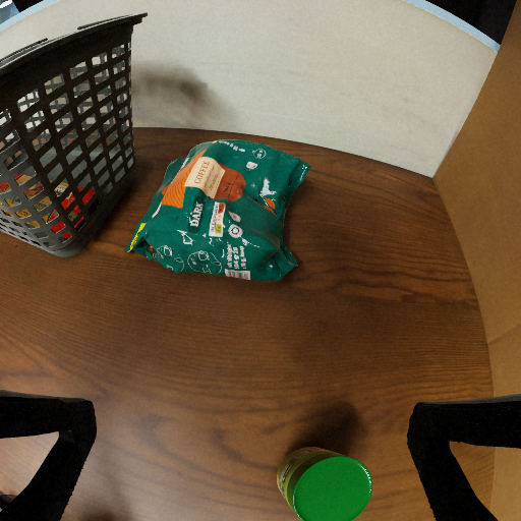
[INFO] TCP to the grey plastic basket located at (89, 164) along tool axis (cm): 18.4
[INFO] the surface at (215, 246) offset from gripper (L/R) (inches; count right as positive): -1.7
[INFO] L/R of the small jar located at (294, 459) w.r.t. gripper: right
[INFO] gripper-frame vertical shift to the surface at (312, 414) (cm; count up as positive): -9.5
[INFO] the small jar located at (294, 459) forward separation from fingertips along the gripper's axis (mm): 140
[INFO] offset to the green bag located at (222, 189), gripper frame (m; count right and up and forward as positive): [-0.045, 0.168, 0.251]
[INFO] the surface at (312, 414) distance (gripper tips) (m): 0.224
